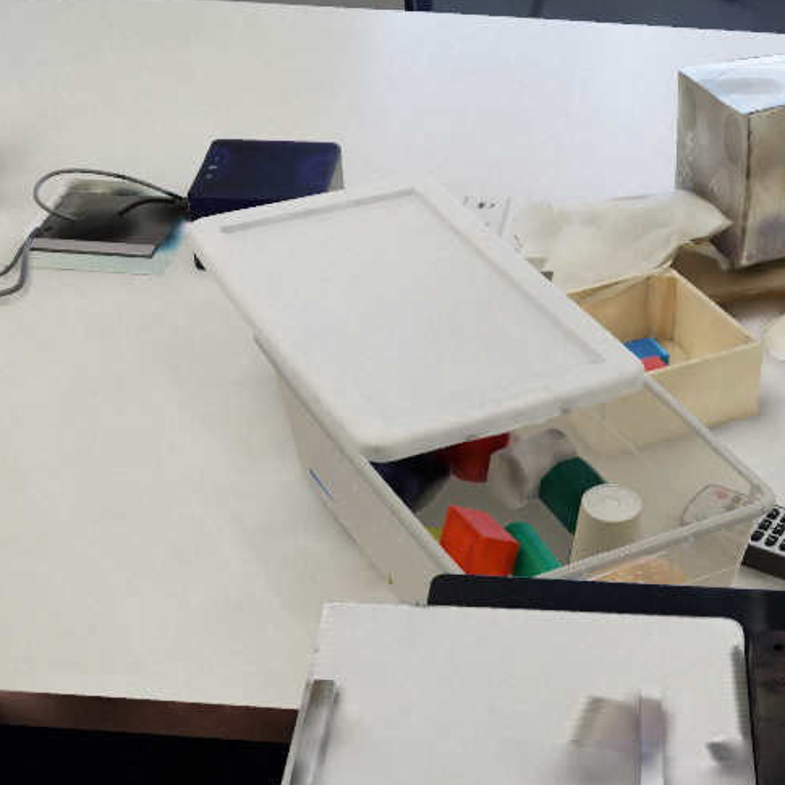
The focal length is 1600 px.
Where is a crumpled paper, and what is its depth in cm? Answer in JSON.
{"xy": [623, 246], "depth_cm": 128.9}
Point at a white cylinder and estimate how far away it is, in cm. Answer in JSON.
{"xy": [546, 450], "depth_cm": 107.9}
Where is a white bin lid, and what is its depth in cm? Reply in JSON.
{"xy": [382, 269], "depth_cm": 113.9}
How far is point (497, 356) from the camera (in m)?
1.039
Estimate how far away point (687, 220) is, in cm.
127.3
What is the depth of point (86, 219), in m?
1.459
